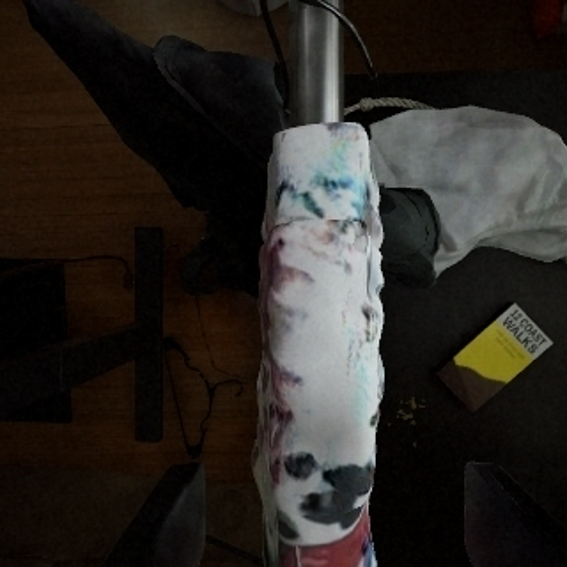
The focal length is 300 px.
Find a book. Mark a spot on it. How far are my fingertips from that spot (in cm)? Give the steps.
Where the fingertips would meet: pixel (331, 486), depth ≈ 7.5 cm
Book: pixel (488, 369), depth ≈ 50.0 cm
Ahead = object depth - fingertip depth = 50.0 - 7.5 = 42.5 cm
Right of the fingertips ≈ 29.3 cm
Down from the fingertips ≈ 9.1 cm
Distance = sqrt(ahead^2 + right^2 + down^2) = sqrt(42.5^2 + 29.3^2 + 9.1^2) = 52.4 cm
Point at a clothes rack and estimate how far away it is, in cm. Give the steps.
Location: (316, 89)
Opposite edges: (316, 7), (316, 123)
Span in pixels = 123 - 7 = 116 px
True span ≈ 4.0 cm
Depth = focal length * true span / span in pixels = 300 * 4.0 / 116 = 10.3 cm
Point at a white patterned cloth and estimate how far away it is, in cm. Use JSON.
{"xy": [323, 484], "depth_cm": 10.7}
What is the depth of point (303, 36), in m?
0.106
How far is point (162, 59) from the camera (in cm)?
20.3
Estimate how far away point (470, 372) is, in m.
0.501
